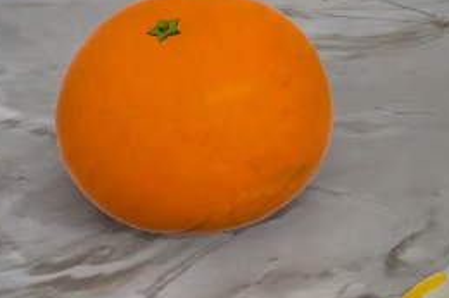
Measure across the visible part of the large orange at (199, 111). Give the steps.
Real span ≈ 7.3 cm
Opposite edges: (55, 111), (332, 111)
Span in pixels = 332 − 55 = 277 px
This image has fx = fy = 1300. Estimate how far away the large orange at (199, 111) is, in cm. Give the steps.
Distance from the camera = focal length × real span / span in pixels = 1300 × 7.3 / 277 = 34.3 cm
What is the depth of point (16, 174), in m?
0.381
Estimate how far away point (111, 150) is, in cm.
32.9
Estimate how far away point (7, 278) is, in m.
0.327
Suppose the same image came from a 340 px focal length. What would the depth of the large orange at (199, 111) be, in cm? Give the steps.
Distance from the camera = focal length × real span / span in pixels = 340 × 7.3 / 277 = 9.0 cm
